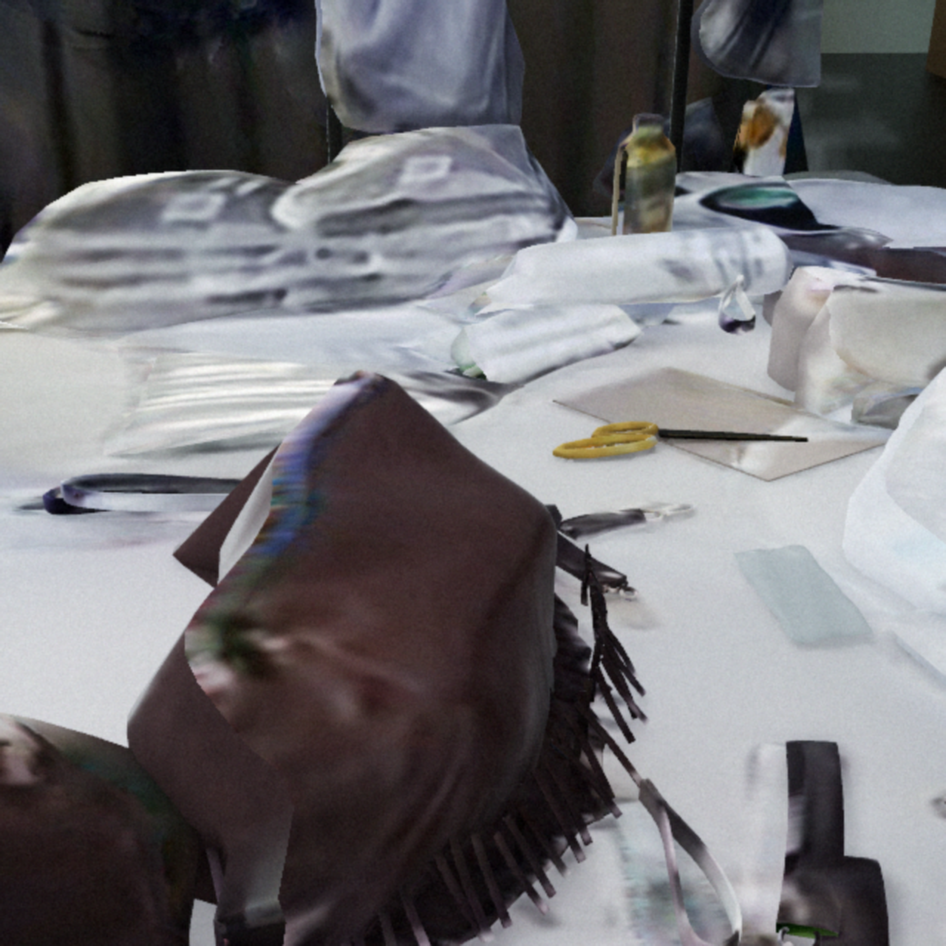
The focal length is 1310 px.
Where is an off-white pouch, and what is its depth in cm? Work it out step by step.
Location: (869, 345)
Edge pixels: (841, 422), (862, 275)
Size in the image = sqrt((862 - 841)^2 + (422 - 275)^2) = 148 px
True size: about 15.6 cm
Distance = focal length * true size / size in the image = 1310 * 15.6 / 148 = 138.1 cm
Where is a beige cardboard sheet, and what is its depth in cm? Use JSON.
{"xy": [689, 405], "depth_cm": 141.2}
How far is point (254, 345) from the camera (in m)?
1.52
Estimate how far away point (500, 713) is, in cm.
75.4
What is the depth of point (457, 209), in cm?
164.3
